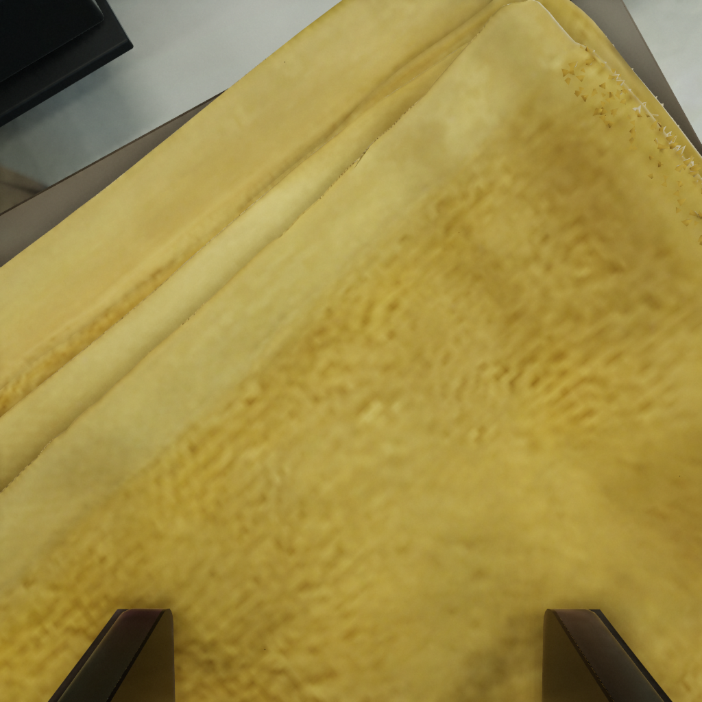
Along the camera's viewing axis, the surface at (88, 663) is 7 centimetres out.
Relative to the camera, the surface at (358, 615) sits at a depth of 9 centimetres.
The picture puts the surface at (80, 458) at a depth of 9 centimetres.
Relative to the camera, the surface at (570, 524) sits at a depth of 10 centimetres.
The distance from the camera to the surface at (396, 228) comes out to 9 centimetres.
